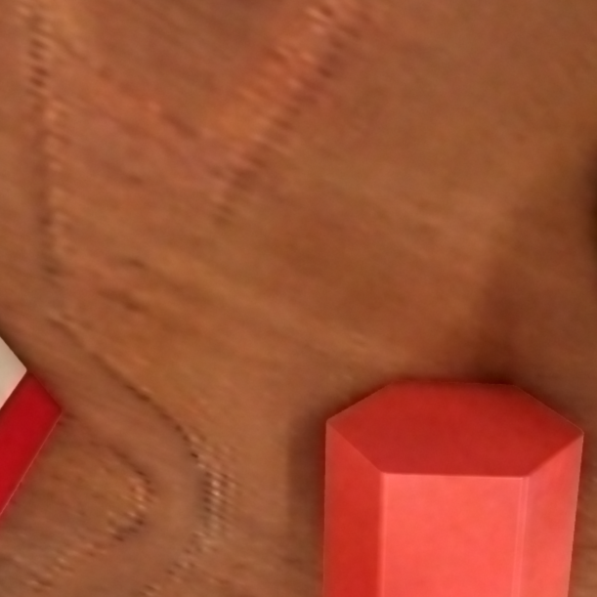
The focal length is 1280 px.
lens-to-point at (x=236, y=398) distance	22.5 centimeters
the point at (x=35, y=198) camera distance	21.6 centimeters
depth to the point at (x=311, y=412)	22.5 centimeters
